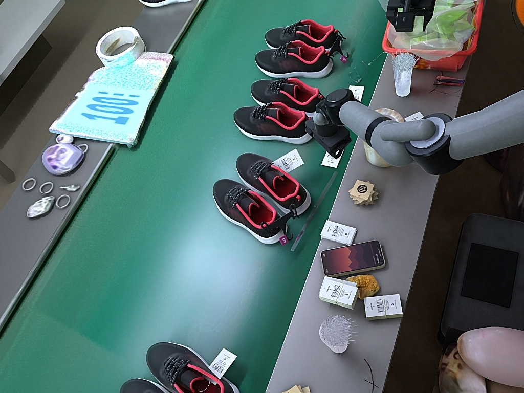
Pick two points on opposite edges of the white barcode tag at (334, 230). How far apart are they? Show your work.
Actual size ≈ 8.0 cm
Edges: (323, 227), (353, 236)
Size in the image = √((353 − 323)² + (236 − 227)²) = 31 px
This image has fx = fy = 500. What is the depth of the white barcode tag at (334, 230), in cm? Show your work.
Distance from the camera = focal length × actual size ÷ size in the image = 500 × 8.0 ÷ 31 = 129.0 cm
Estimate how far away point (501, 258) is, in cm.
167.9
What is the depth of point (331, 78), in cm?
160.2
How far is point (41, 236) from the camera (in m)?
1.52
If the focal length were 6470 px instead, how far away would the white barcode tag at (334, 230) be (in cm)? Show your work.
Distance from the camera = focal length × actual size ÷ size in the image = 6470 × 8.0 ÷ 31 = 1669.7 cm
